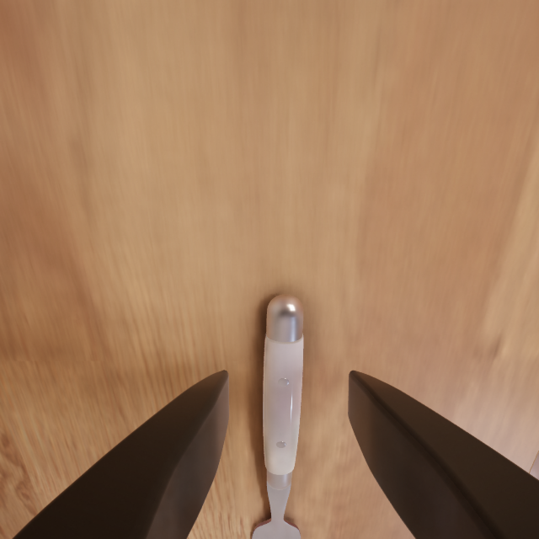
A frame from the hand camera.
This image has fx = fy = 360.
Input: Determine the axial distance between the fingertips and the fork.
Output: 1.4 centimetres
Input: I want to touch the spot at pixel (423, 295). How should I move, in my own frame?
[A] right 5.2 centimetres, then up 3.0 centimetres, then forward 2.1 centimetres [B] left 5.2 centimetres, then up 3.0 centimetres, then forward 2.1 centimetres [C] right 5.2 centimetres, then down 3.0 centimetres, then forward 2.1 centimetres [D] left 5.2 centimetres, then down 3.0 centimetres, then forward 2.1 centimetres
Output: A
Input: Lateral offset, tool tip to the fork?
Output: left 0.2 centimetres
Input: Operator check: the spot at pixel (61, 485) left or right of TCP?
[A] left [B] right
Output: A
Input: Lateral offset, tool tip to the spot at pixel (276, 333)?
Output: left 0.4 centimetres
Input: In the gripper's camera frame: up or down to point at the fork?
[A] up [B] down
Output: A
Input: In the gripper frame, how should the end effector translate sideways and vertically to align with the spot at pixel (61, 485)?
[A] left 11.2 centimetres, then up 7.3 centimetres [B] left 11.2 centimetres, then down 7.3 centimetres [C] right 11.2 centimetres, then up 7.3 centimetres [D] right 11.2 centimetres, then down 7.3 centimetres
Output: B
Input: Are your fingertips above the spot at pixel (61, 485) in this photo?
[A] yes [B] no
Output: A
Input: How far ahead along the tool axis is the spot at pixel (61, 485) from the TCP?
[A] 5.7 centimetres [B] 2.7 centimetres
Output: A
